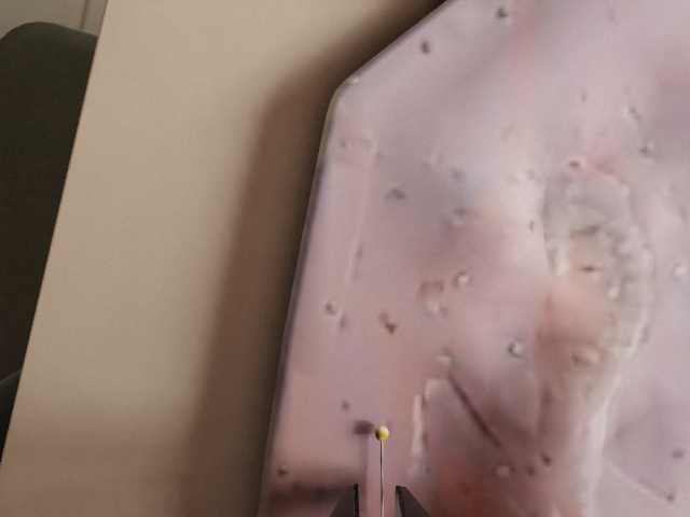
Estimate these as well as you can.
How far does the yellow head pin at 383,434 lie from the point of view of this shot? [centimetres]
Its depth is about 19.3 centimetres.

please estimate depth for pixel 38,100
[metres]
Close to 0.854 metres.

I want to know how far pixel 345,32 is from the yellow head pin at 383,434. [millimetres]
approx 100 millimetres

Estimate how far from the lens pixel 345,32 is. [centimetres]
20.4 centimetres.

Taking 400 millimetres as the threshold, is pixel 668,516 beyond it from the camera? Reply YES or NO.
NO

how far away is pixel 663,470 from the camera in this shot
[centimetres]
Somewhere near 18.0 centimetres.

